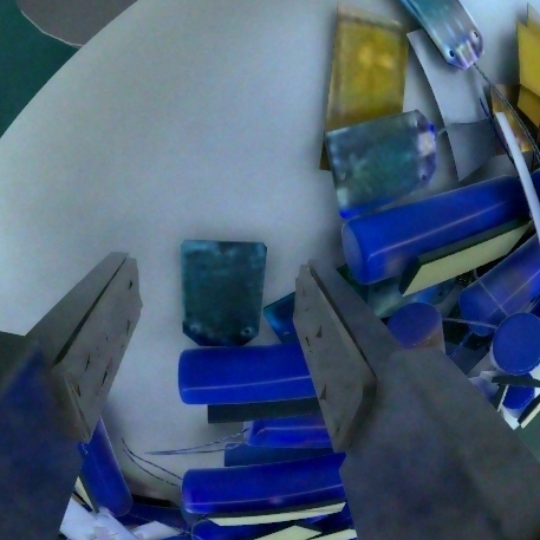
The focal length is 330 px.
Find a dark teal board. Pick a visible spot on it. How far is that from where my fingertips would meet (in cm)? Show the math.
Where the fingertips would meet: at (217, 290), depth: about 7.3 cm
Dark teal board: at (229, 284), depth: about 9.5 cm
Ahead = object depth - fingertip depth = 9.5 - 7.3 = 2.2 cm
Right of the fingertips: about 0.3 cm
Down from the fingertips: about 0.2 cm
Total distance = sqrt(ahead^2 + right^2 + down^2) = sqrt(2.2^2 + 0.3^2 + 0.2^2) = 2.2 cm
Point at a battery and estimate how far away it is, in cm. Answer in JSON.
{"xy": [447, 234], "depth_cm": 7.3}
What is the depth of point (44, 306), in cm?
10.3
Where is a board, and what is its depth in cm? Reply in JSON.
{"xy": [395, 151], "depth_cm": 8.0}
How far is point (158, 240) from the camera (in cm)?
9.4
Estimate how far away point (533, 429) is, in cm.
15.6
